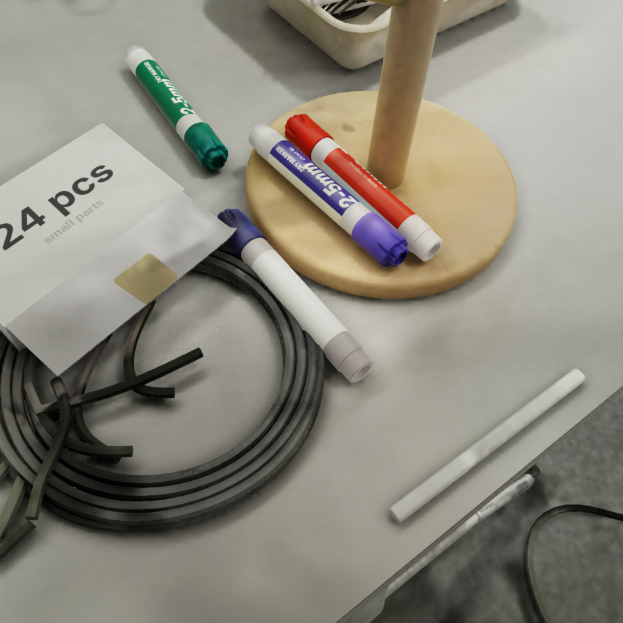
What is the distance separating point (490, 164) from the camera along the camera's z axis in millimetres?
402

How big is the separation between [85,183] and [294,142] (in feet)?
0.40

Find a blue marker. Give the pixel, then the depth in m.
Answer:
(320, 190), 0.361 m

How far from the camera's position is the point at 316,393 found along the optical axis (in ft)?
1.03

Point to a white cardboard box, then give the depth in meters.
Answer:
(74, 246), 0.328 meters

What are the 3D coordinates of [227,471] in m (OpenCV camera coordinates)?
(-0.037, 0.071, 0.289)

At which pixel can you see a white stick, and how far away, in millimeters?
[422, 497], 291 millimeters

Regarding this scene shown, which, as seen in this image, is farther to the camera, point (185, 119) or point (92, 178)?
point (185, 119)

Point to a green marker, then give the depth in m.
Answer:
(182, 122), 0.406 m

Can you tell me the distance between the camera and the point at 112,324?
31.2 cm

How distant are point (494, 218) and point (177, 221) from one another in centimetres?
18.0

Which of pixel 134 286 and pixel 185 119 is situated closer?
pixel 134 286

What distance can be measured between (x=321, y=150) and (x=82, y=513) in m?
0.23

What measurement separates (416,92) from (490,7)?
0.782 feet

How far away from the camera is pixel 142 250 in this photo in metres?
0.33

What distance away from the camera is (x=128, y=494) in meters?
0.28

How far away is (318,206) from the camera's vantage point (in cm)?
36.8

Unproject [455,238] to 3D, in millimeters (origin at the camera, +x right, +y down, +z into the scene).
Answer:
(81, -41, 367)

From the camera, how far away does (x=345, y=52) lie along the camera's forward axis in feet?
1.47

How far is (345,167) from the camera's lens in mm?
370

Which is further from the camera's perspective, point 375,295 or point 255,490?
point 375,295
